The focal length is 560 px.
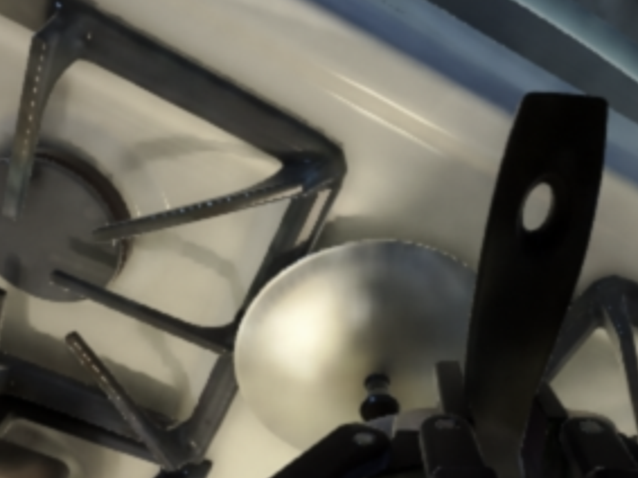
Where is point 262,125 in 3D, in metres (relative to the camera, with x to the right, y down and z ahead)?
(-0.023, -0.049, 0.267)

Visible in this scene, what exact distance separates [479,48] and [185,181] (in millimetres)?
175

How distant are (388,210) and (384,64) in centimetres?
6.8

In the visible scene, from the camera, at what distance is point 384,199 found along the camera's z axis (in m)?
0.281

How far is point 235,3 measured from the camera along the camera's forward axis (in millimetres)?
254

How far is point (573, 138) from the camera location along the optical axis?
0.348 ft

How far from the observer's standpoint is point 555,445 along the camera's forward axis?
0.118 m

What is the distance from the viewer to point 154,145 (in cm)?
31.8

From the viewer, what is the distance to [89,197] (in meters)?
0.300

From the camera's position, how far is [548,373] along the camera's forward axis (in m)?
0.297

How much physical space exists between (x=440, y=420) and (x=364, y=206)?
0.577ft

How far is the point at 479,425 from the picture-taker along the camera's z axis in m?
0.140

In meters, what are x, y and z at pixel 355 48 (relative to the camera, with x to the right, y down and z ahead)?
(0.018, -0.079, 0.253)

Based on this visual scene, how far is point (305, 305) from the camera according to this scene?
0.278 metres

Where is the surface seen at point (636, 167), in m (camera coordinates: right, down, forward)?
(0.161, -0.034, 0.271)
